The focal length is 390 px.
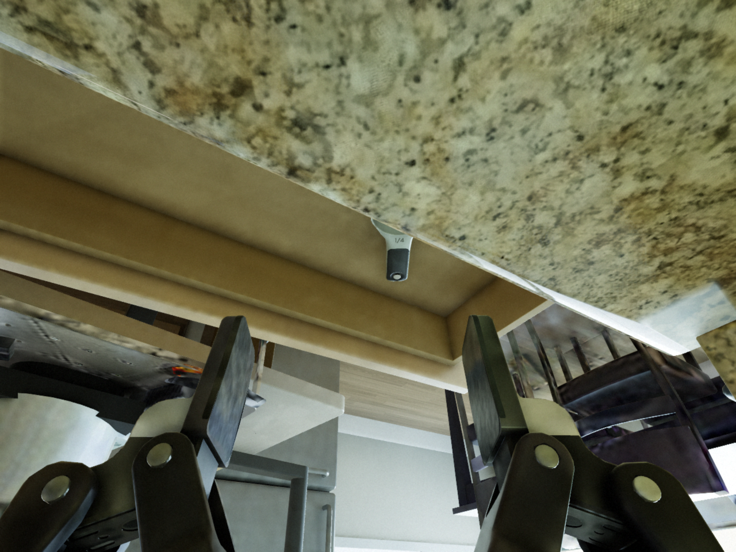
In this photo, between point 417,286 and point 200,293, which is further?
point 417,286

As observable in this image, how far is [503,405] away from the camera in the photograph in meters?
0.095

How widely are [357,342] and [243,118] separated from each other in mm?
319

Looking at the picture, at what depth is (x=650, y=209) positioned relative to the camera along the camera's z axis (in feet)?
0.775

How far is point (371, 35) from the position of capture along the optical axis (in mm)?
162

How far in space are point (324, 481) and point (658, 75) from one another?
1.788 meters

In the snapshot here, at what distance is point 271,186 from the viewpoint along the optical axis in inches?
15.13

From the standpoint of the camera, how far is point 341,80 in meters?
0.176

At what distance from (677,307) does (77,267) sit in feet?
1.644

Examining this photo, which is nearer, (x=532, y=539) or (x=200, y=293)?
(x=532, y=539)

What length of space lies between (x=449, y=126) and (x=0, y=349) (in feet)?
1.614

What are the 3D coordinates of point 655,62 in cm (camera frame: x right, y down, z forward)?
(12.6, -9.3, 17.3)

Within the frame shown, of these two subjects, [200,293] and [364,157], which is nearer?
[364,157]

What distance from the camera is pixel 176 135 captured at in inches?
13.45

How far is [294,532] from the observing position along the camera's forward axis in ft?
2.431

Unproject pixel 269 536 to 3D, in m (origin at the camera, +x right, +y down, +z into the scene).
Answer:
(-0.359, 0.948, 1.438)

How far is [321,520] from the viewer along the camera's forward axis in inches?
61.53

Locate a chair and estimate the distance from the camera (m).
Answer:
(629,376), 1.446 m
